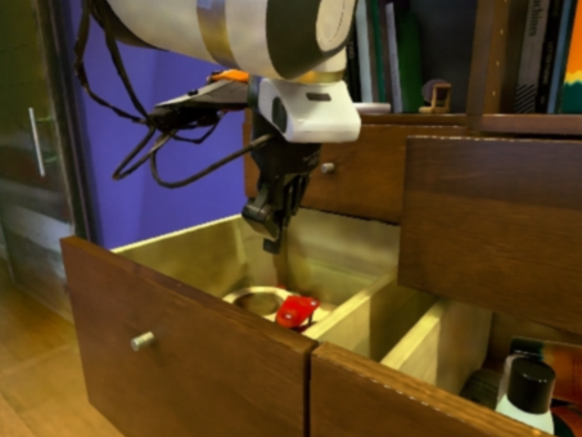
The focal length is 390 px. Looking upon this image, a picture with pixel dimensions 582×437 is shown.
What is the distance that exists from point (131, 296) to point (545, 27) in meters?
0.58

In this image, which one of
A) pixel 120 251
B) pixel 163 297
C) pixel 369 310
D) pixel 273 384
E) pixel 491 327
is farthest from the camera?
pixel 491 327

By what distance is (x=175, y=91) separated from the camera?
1.36 meters

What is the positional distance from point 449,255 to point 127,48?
61.12 inches

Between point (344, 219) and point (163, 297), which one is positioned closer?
point (163, 297)

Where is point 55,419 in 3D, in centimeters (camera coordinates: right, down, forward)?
(-86.3, 74.0, 146.9)

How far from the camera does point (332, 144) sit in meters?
0.53

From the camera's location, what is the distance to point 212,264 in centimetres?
58.1

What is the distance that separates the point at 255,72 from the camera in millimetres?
260

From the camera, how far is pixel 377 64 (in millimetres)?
702

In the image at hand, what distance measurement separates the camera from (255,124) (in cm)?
37.2

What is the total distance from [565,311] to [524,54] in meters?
0.41

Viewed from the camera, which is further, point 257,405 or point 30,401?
point 30,401

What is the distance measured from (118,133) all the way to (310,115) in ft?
5.13

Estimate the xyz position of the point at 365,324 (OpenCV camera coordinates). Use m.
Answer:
(0.068, 0.096, 0.351)

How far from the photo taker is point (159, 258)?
0.51 m

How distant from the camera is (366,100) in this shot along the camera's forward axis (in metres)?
0.71
